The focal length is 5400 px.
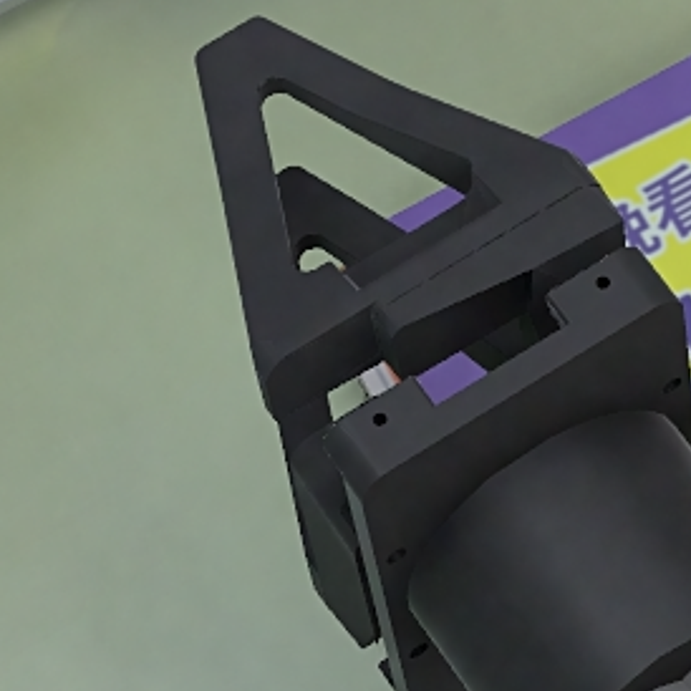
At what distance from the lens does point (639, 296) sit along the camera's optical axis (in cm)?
91.5

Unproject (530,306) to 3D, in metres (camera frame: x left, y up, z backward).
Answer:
(-0.032, 0.007, -0.938)

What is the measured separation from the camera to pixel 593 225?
0.925 meters

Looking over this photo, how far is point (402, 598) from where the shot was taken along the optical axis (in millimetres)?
947

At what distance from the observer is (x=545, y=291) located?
0.932m

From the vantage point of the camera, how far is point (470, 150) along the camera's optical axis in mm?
939

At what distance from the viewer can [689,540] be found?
36.30 inches

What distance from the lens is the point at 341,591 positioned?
0.986m

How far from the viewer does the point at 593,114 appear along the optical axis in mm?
1220

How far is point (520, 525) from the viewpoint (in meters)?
0.924
